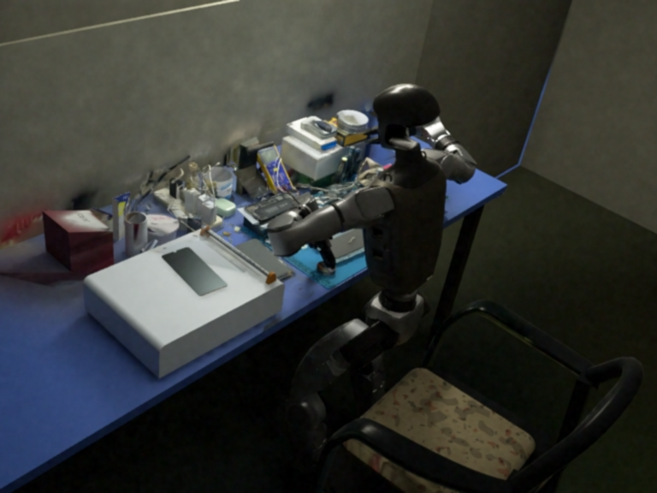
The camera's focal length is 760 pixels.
the white machine located at (x=192, y=325) range from camera = 1.53 m
viewer distance to the black smartphone screen located at (x=187, y=262) = 1.69 m
farthest of the point at (x=506, y=18) and the point at (x=51, y=163) = the point at (x=506, y=18)
farther target (the armchair located at (x=461, y=433), the point at (x=638, y=357)) = the point at (x=638, y=357)
distance from camera to the point at (x=630, y=334) = 3.08 m
distance from the armchair located at (x=461, y=433) to the point at (x=459, y=35) = 1.69 m
the point at (x=248, y=182) z distance from camera = 2.11 m
